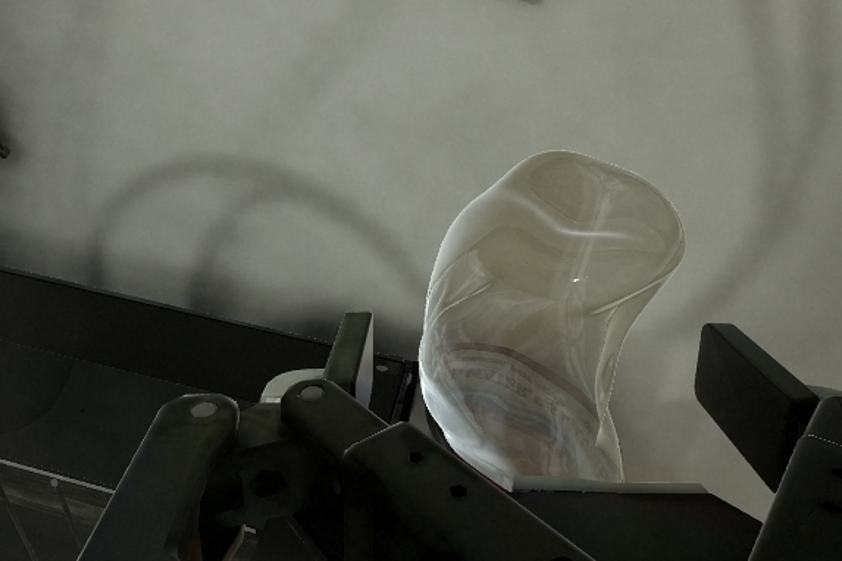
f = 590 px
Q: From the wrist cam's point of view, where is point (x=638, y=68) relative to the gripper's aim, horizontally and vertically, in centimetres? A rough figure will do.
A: 3 cm right / 7 cm up
